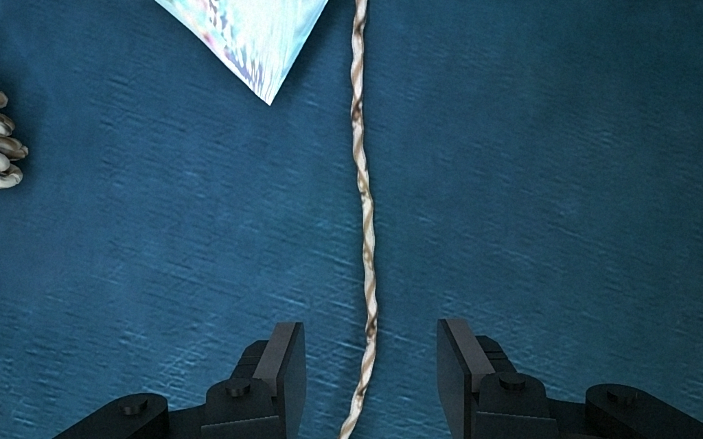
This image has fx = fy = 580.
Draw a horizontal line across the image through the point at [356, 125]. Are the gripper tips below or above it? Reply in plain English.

The gripper tips appear below the point at [356, 125] in the image.

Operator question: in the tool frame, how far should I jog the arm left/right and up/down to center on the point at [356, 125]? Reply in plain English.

In the gripper's frame, pointing the fingers straight at the point at [356, 125] calls for a shift of 0.4 cm to the left and 6.0 cm up.

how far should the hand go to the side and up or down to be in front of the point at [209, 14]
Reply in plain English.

Go 5.5 cm to the left and 9.8 cm up.

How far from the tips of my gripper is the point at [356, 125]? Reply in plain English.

Close to 11.1 cm.

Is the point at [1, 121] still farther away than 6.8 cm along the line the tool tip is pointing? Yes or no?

Yes

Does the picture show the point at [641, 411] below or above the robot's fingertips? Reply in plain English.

In the picture, the point at [641, 411] is below the robot's fingertips.

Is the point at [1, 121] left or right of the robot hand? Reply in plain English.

Should be left.

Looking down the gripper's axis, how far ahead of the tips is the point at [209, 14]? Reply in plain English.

Something like 6.7 cm.

